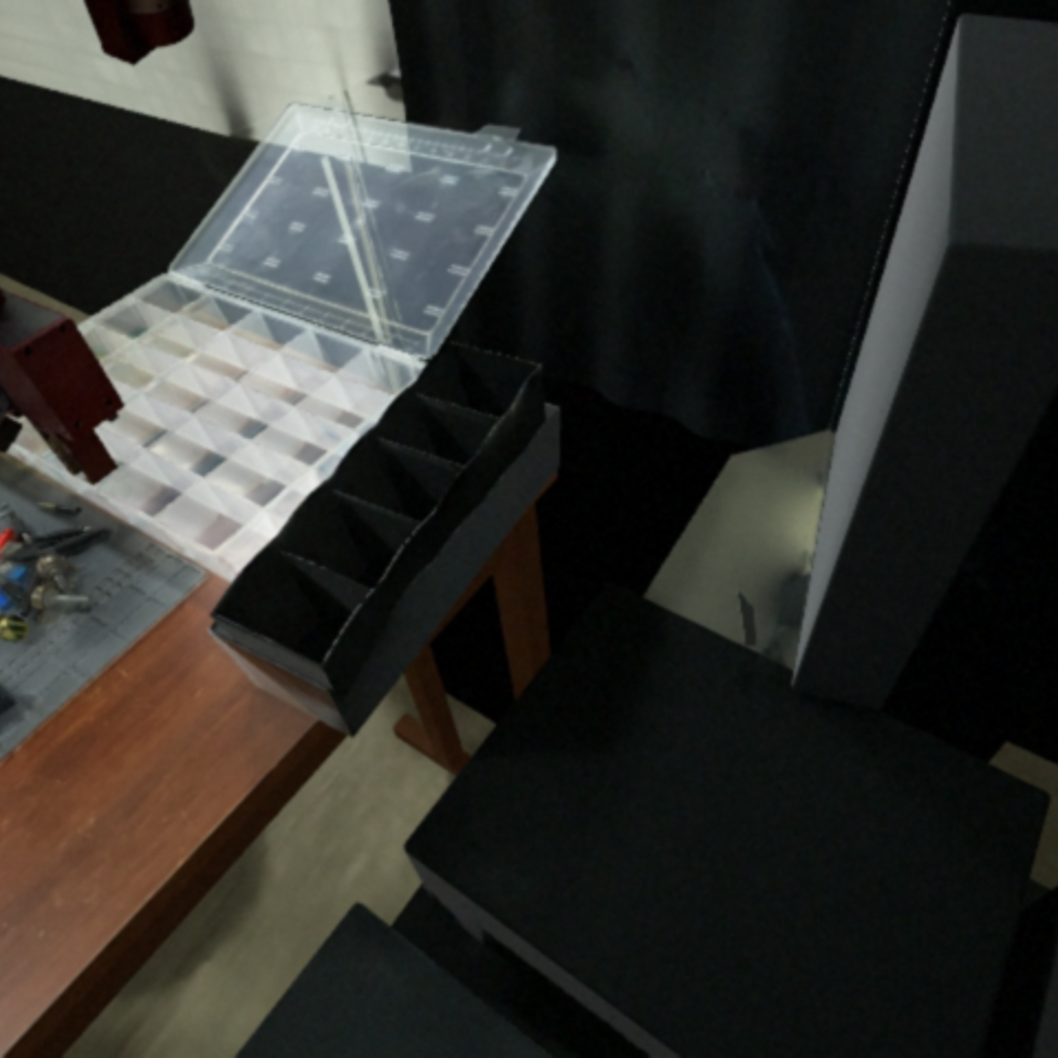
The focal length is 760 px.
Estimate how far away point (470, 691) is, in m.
1.273
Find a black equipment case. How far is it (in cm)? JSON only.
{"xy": [706, 805], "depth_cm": 47.8}
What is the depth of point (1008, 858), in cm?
44.7
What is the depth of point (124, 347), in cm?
69.4
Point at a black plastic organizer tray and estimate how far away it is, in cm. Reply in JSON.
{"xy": [492, 439], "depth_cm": 50.3}
